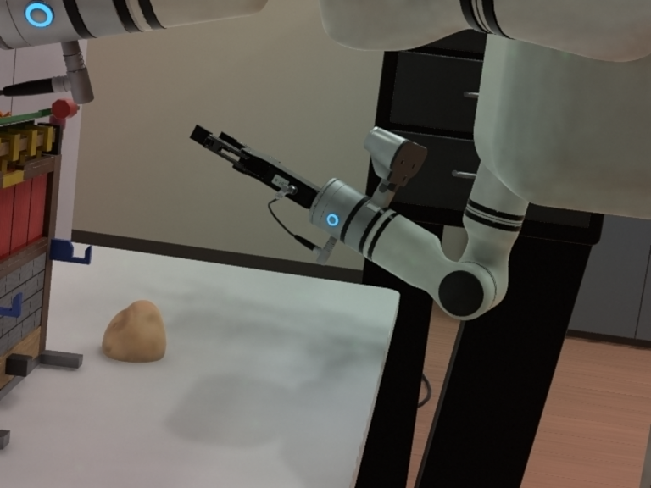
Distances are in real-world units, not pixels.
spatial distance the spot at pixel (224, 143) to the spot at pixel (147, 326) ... 26.3 centimetres.
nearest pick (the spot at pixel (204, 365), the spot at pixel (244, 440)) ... The spot at pixel (244, 440).
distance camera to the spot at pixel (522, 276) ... 184.5 centimetres.
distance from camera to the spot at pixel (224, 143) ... 116.9 centimetres.
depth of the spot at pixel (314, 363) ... 104.6 centimetres.
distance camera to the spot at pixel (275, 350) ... 107.5 centimetres.
